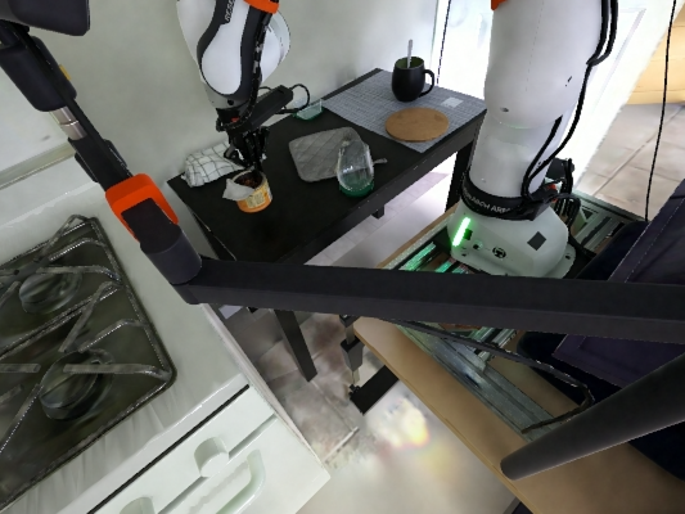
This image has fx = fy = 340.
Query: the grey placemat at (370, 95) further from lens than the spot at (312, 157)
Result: Yes.
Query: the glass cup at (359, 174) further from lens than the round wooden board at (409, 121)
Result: No.
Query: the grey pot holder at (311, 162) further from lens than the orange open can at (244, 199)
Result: Yes.
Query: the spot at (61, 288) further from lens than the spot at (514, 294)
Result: Yes.
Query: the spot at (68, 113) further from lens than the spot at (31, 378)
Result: No.
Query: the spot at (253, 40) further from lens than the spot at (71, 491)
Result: Yes.
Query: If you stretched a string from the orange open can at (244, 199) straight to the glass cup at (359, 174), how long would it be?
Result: About 10.8 inches.
